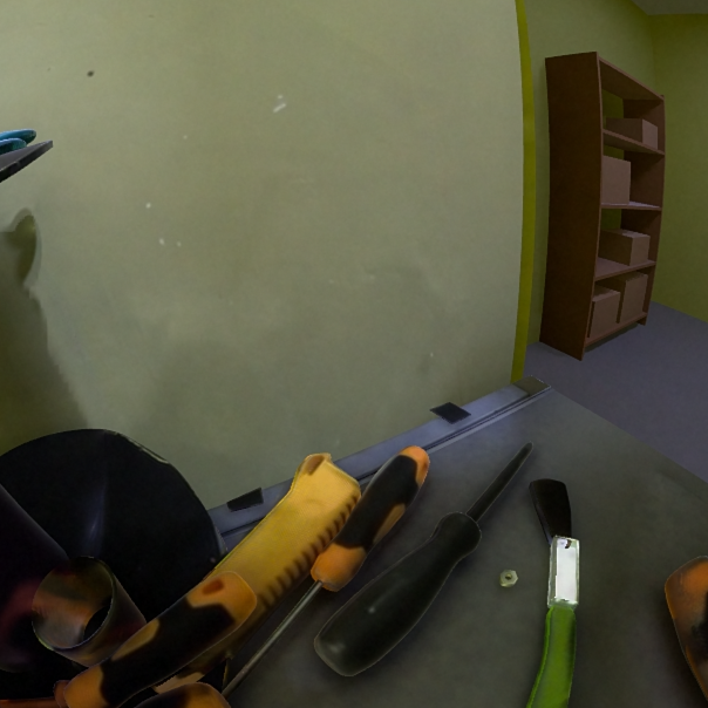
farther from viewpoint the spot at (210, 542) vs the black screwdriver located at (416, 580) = the spot at (210, 542)
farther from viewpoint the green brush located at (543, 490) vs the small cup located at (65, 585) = the green brush
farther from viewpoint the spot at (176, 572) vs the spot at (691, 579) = the spot at (176, 572)
